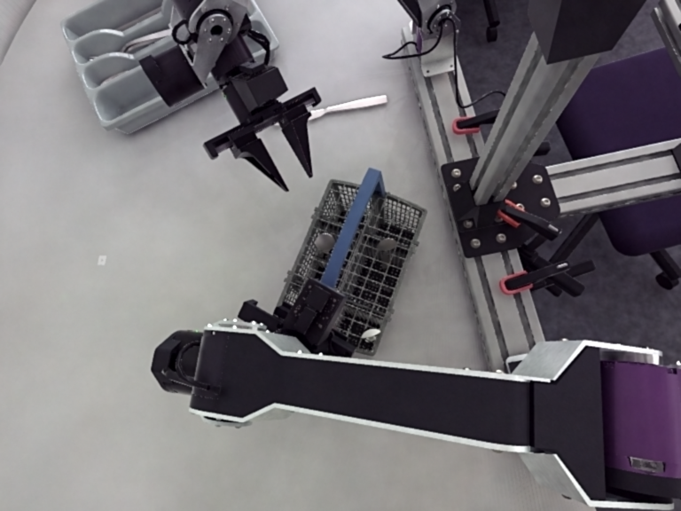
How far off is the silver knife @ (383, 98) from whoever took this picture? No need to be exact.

78 centimetres

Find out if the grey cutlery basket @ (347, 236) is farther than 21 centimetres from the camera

yes

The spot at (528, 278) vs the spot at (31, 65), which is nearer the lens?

the spot at (528, 278)

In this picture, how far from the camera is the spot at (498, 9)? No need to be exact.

167 centimetres

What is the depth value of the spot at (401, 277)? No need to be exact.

57 centimetres

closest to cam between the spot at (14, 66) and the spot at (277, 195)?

the spot at (277, 195)

